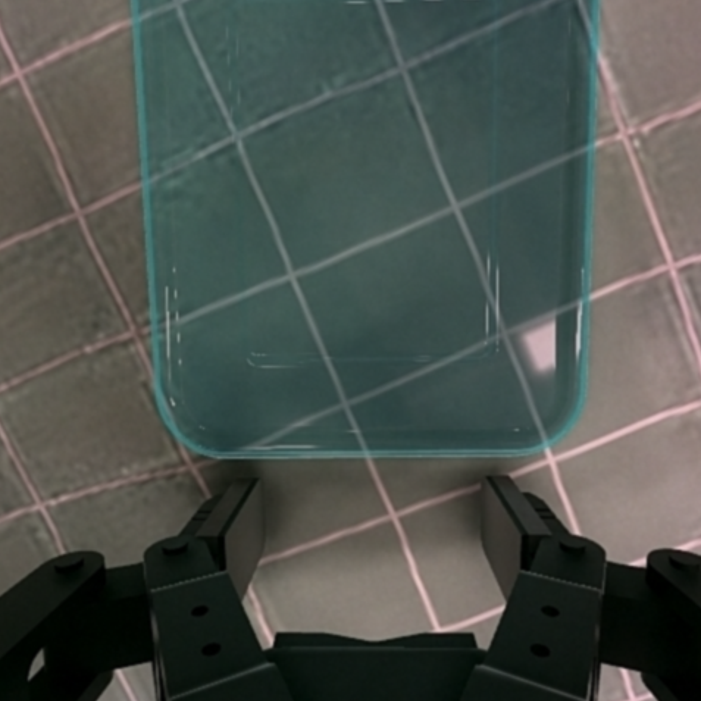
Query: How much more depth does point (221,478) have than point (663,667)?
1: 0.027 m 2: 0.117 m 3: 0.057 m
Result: 3
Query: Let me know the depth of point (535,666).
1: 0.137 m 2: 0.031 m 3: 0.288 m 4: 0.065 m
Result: 4
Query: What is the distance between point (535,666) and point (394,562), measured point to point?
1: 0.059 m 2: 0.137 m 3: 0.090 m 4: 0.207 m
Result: 3
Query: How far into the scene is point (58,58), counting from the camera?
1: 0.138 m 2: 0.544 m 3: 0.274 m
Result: 1
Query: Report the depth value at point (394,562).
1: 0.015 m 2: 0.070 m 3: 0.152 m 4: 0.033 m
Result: 3
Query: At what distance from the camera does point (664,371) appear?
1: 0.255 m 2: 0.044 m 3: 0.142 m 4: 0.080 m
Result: 3
